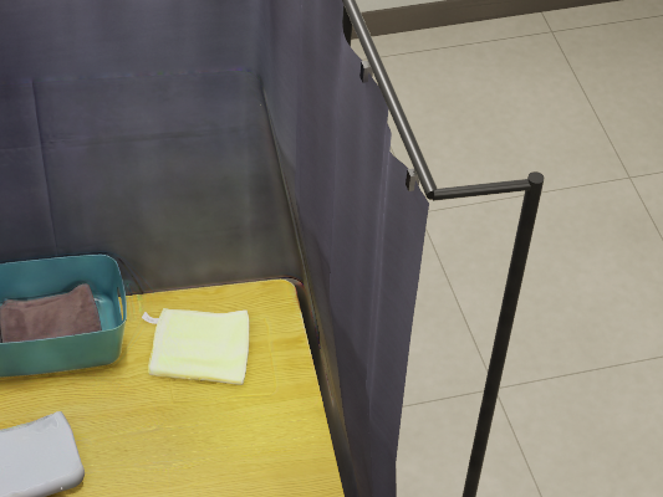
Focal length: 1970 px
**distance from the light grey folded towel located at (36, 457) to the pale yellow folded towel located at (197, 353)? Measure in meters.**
About 0.39 m.

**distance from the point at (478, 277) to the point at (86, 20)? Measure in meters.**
About 1.83 m.

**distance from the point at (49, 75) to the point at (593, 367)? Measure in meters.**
About 1.86 m.

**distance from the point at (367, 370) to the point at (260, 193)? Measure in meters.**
About 0.79 m.

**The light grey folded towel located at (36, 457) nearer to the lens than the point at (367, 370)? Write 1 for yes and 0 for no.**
0

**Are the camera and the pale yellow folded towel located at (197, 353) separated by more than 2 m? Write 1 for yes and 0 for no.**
1

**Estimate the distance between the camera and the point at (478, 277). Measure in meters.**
About 5.04 m.

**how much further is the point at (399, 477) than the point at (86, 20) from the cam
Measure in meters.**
About 1.14 m.

